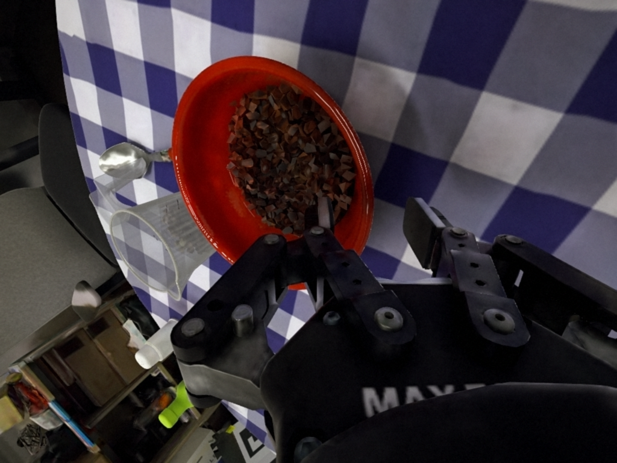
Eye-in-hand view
Distance of the dark brown chunks at x=325, y=133 from camera < 13 cm?
Answer: no
Depth of the clear measuring cup at x=156, y=246 from the viewer (centimeters)? Round it. Digits only.
Answer: 31
Can you tell how far the white shaker bottle at x=158, y=343 is from the camera (centimeters)? Round it. Digits only.
Answer: 45
